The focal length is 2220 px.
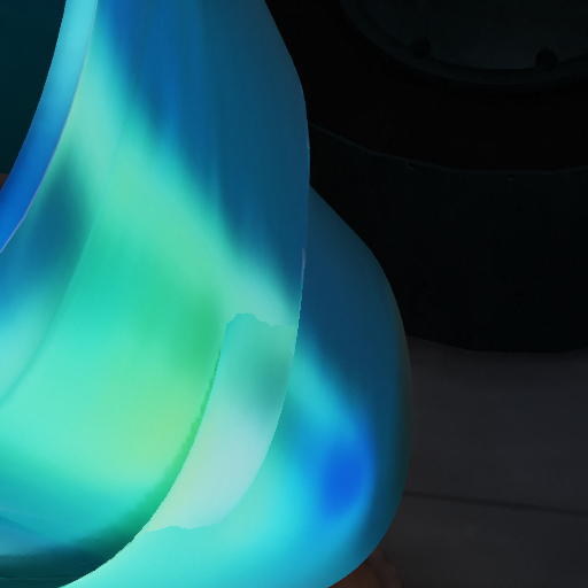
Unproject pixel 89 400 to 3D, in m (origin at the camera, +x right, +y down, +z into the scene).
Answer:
(-0.034, 0.018, 0.373)

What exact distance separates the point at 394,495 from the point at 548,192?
932 mm

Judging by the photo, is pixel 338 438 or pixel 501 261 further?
pixel 501 261

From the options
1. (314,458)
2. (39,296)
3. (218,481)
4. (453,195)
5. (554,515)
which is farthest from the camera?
(554,515)

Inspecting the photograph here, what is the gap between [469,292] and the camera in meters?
1.558

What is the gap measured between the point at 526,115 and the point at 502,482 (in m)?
0.291

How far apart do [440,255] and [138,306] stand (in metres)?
1.157

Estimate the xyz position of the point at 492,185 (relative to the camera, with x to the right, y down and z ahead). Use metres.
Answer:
(0.130, -0.071, 1.455)

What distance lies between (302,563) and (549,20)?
101.2 cm

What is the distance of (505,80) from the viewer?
147.6cm

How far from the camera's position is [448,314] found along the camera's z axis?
5.214 feet

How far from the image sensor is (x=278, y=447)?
0.455 metres

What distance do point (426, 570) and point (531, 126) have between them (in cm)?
33.1

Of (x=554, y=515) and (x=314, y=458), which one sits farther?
(x=554, y=515)

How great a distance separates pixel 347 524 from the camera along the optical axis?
513 mm

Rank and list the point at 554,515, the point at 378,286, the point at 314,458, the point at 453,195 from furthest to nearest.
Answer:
the point at 554,515 → the point at 453,195 → the point at 378,286 → the point at 314,458

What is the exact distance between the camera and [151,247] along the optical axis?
38.7 centimetres

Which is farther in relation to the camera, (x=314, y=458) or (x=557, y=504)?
(x=557, y=504)

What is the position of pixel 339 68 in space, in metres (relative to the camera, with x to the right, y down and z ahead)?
(0.031, -0.154, 1.512)

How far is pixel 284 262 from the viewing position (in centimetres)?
45.2

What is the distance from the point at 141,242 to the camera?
0.383 metres

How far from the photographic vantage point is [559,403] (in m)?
1.642
